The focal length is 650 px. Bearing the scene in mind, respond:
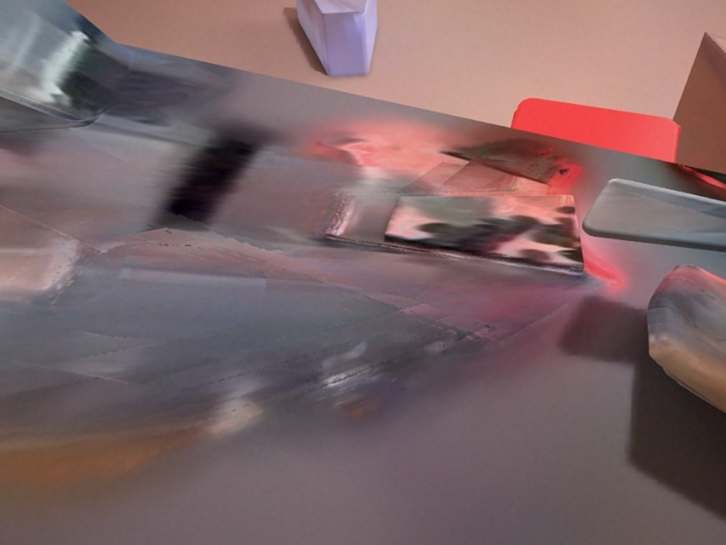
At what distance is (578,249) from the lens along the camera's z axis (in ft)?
2.923

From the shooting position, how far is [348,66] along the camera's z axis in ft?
7.121

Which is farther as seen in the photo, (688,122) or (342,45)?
(342,45)

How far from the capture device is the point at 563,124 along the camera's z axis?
4.401 ft

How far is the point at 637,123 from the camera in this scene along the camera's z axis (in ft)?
4.342

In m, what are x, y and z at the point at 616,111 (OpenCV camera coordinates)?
(0.525, -0.332, 1.351)

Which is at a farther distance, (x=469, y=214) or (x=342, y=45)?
(x=342, y=45)

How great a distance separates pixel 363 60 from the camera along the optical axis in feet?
7.050

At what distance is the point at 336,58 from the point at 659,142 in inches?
46.38

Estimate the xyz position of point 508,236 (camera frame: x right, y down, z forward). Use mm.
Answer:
(204, -51, 915)

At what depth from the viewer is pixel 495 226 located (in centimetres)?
92.9

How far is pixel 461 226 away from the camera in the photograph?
0.934m

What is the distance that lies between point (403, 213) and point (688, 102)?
1.053m

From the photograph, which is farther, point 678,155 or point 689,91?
point 678,155

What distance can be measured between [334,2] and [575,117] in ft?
3.369

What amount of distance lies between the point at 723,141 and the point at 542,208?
2.771ft

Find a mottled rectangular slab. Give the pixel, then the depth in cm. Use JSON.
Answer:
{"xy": [476, 221], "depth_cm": 93.7}

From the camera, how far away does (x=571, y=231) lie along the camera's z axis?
0.911 m
